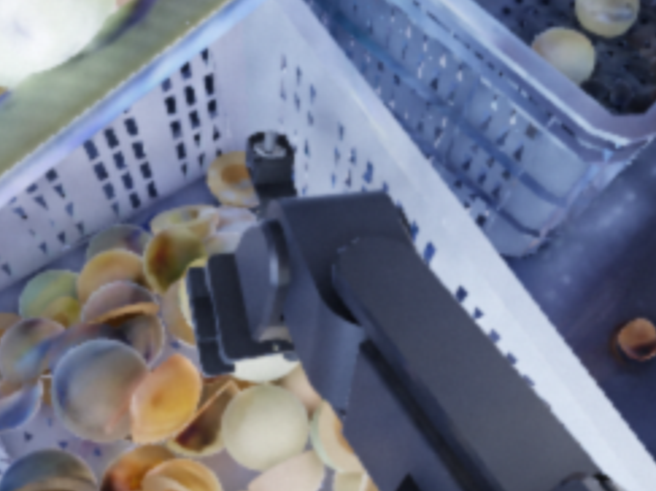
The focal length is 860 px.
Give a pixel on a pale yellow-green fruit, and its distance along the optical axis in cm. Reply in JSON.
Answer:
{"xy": [611, 17], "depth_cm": 87.0}

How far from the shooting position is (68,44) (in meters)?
0.333

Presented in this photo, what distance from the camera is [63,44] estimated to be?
1.089 ft

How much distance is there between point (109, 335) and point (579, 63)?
0.519m

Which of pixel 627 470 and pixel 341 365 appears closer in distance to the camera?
pixel 341 365

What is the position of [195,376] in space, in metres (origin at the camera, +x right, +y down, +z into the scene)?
(-0.094, 0.094, 0.612)

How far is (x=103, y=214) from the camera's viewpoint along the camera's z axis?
2.482ft

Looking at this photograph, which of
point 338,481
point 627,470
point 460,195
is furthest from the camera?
point 460,195

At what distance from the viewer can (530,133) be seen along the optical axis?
848mm

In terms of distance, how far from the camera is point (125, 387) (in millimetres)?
604

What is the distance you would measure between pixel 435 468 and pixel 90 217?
506 millimetres

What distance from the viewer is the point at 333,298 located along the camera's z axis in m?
0.376

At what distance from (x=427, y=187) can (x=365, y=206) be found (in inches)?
4.43

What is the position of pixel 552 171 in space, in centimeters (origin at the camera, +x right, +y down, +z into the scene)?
(16.9, -5.6, 64.8)

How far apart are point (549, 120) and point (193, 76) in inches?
10.58

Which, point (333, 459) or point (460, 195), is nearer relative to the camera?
point (333, 459)

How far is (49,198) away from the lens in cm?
68.5

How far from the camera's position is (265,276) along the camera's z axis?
0.428 metres
